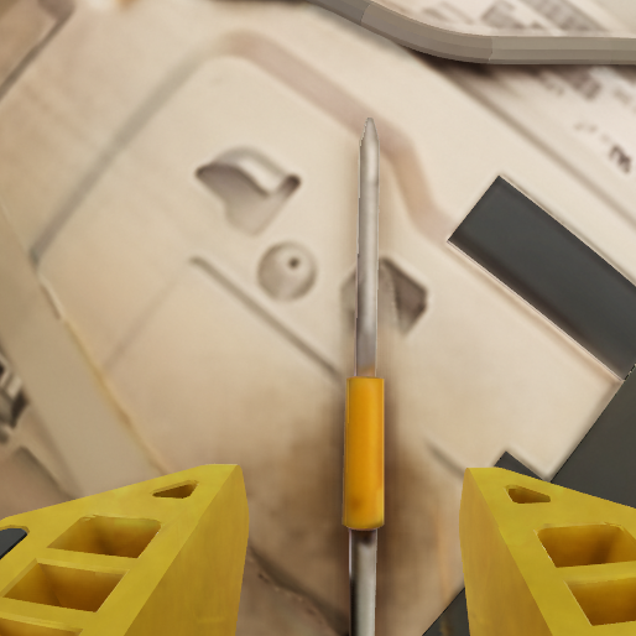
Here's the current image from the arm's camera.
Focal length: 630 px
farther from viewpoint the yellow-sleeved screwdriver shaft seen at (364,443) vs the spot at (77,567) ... yellow-sleeved screwdriver shaft seen at (364,443)
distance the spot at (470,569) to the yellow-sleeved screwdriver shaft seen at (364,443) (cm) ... 6.0
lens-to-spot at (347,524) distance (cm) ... 14.3
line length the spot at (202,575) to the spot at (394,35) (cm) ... 14.1
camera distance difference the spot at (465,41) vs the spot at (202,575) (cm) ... 8.1
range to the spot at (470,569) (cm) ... 8.5
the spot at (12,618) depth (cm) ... 5.0
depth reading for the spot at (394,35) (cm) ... 15.7
